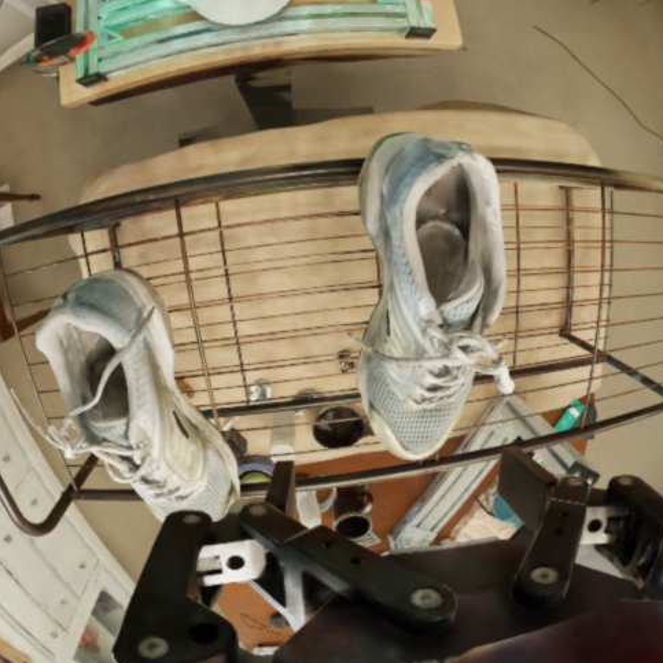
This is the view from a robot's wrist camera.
Prompt: farther from camera: the drawer at (15,606) than the sneaker at (438,283)? Return a boolean.
Response: True

Prompt: How much distance separates the camera from the shoe rack at (301,176)? I need it in millimetres.
Response: 284 mm

Prompt: How far is the surface at (33,614) from where the picture was taken? I need it in millimetres.
Response: 1001 mm

Prompt: Is it the case that the surface at (492,582) lies farther from the camera than the surface at (562,17)? Return a boolean.
Response: False

